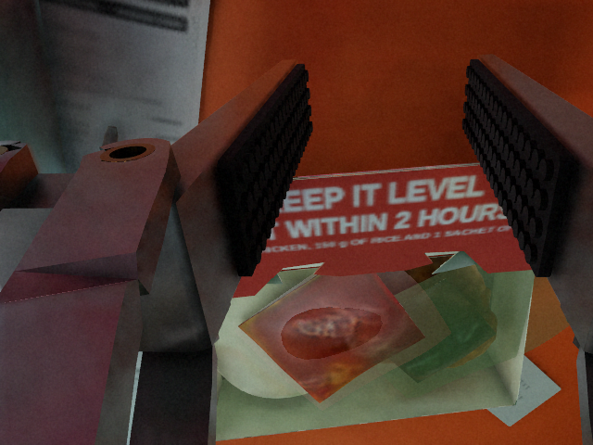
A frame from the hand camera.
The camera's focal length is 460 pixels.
In this camera frame, is the red sauce sachet at [346, 330] above or below where the gripper is pointing, i.e. should it move up or down?

Down.

how far in front of the tool tip is the red sauce sachet at [346, 330], along the approach

4.5 cm.

Where's the spot at [525, 10] relative to the claw, left or right?

Right.

Does the red sauce sachet at [346, 330] lie on the left-hand or right-hand side of the gripper?

Left.

In the tool frame, what's the up-or-down component of the offset to the spot at [573, 424] from the tool axis?

27.6 cm down.

What lateral offset do the fingertips have to make up to be aligned with the spot at [86, 85]?

13.9 cm left.

Say whether the arm needs to shift left or right to align with the spot at [573, 424].

Right.

In the approach direction, what's the distance between the fingertips and the spot at [86, 85]?

8.1 cm.

